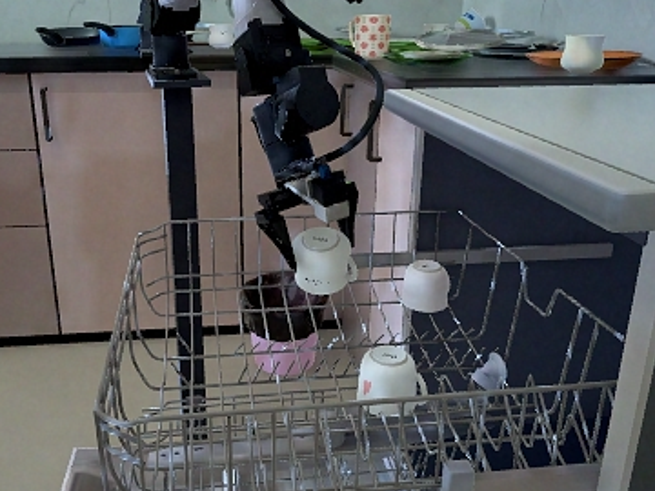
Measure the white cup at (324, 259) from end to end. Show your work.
Real span: about 8.4 cm
Edges: (321, 227), (328, 294)
Span in pixels = sqrt((328 - 321)^2 + (294 - 227)^2) = 67 px
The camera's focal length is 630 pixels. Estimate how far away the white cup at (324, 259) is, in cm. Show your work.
Depth = focal length * real span / span in pixels = 630 * 8.4 / 67 = 79.0 cm
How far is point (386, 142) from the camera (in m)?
1.336
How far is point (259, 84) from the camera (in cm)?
75.1
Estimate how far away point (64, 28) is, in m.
2.021
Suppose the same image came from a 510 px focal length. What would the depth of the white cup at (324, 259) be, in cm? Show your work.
Depth = focal length * real span / span in pixels = 510 * 8.4 / 67 = 63.9 cm
